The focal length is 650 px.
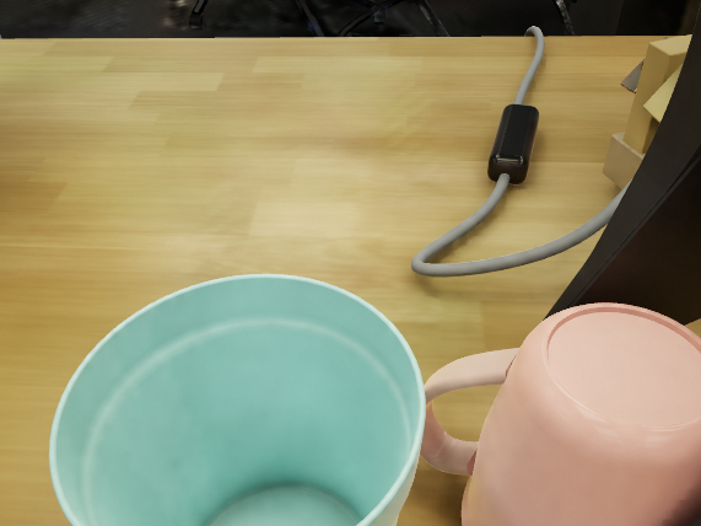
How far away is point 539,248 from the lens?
0.25 m

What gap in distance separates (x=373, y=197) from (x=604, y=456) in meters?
0.21

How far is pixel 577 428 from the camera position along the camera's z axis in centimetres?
13.1

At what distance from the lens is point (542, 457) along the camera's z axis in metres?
0.14

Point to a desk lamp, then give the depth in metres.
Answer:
[659,68], 0.263 metres

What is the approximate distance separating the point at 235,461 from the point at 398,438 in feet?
0.21

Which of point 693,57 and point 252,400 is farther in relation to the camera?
point 252,400

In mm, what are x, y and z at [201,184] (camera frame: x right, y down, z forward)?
(-77, -41, 340)

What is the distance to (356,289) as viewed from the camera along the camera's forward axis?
0.907ft

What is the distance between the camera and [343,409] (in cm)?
17.6

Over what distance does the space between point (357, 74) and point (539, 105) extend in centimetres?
12.0

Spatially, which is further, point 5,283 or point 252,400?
point 5,283

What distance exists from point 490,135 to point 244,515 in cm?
25.1

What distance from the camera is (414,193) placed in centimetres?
32.8

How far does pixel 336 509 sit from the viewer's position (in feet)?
0.65

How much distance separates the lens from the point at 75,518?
0.373 feet

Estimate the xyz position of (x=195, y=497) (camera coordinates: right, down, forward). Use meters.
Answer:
(-0.044, 0.067, 0.187)
